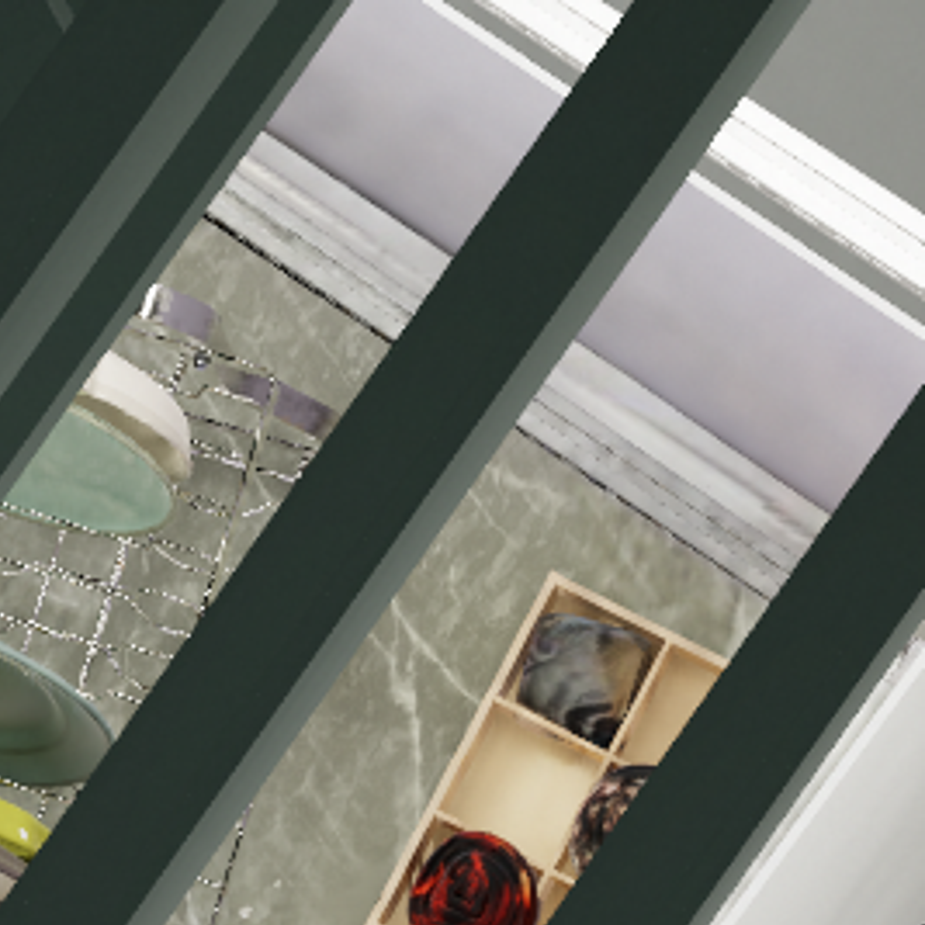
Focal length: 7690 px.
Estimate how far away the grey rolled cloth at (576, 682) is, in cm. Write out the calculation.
Actual size ≈ 6.5 cm
Opposite edges: (556, 723), (606, 623)
Apparent size = √((606 - 556)² + (723 - 623)²) = 112 px
Depth = focal length × actual size / apparent size = 7690 × 6.5 / 112 = 446.3 cm
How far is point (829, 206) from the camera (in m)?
3.620
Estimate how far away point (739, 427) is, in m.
4.401
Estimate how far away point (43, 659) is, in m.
4.526
